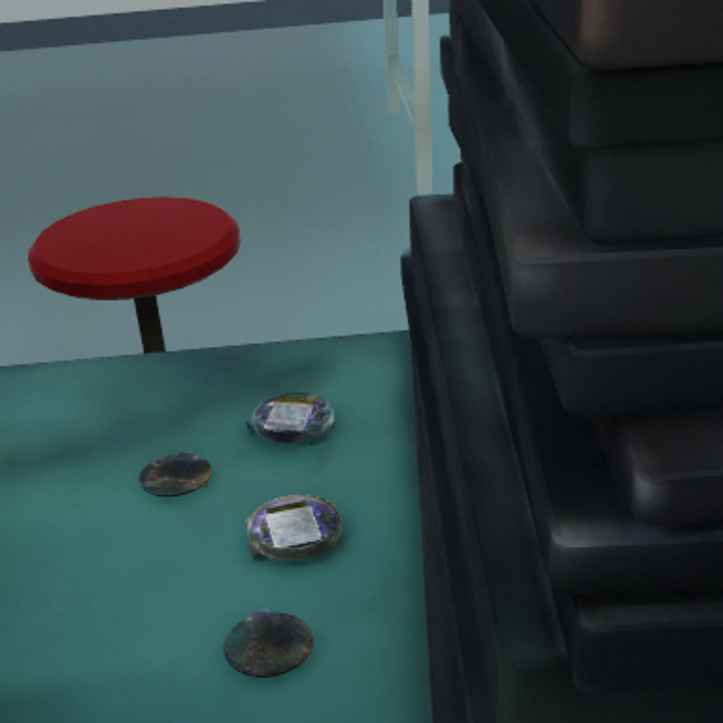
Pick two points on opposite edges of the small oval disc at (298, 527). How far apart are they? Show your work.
Actual size ~ 4.6 cm
Edges: (247, 527), (341, 527)
Apparent size = 341 - 247 = 94 px
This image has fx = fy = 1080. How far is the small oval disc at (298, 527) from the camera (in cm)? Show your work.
Depth = focal length * actual size / apparent size = 1080 * 4.6 / 94 = 52.9 cm
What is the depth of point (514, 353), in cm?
38.5
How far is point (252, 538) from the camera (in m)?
0.511
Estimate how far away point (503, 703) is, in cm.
33.5
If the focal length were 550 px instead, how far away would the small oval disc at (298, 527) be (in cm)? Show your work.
Depth = focal length * actual size / apparent size = 550 * 4.6 / 94 = 26.9 cm
